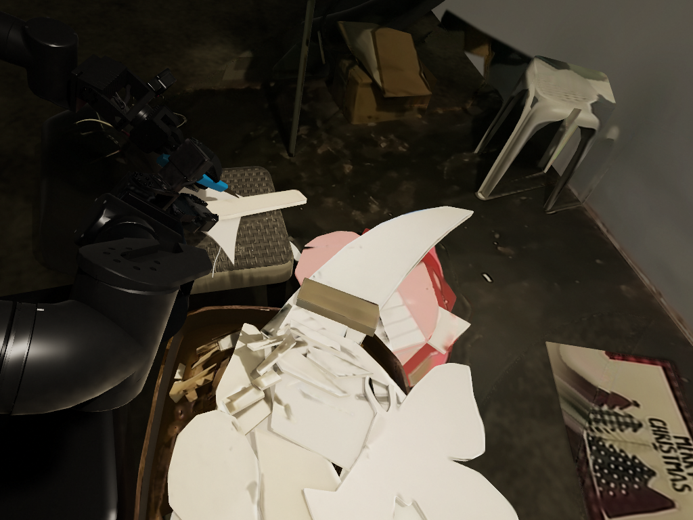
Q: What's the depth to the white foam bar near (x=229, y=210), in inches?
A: 39.7
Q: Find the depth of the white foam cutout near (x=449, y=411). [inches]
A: 31.6
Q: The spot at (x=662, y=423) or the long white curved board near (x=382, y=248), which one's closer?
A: long white curved board near (x=382, y=248)
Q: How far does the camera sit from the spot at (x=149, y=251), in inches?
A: 16.1
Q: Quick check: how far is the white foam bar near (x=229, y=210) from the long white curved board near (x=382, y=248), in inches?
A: 13.9
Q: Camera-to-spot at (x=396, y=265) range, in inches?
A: 40.0
